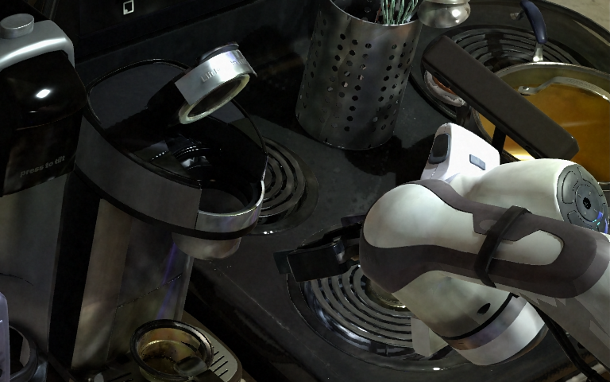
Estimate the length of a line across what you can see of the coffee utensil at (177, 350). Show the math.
Physical size ≈ 8.8 cm
Edge pixels: (129, 350), (213, 350)
Size in pixels = 213 − 129 = 84 px
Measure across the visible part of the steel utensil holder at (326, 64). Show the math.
Physical size ≈ 11.8 cm
Edge pixels: (306, 60), (405, 85)
Size in pixels = √((405 − 306)² + (85 − 60)²) = 102 px
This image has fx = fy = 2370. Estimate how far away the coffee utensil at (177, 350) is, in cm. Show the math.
Distance = focal length × physical size / size in pixels = 2370 × 8.8 / 84 = 248.3 cm
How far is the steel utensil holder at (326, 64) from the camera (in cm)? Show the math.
Distance = focal length × physical size / size in pixels = 2370 × 11.8 / 102 = 274.2 cm
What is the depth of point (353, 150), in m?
2.76
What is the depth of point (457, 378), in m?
2.48
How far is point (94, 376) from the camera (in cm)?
242.8
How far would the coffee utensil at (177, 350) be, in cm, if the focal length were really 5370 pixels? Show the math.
Distance = focal length × physical size / size in pixels = 5370 × 8.8 / 84 = 562.6 cm
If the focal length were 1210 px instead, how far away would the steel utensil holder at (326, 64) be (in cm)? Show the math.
Distance = focal length × physical size / size in pixels = 1210 × 11.8 / 102 = 140.0 cm
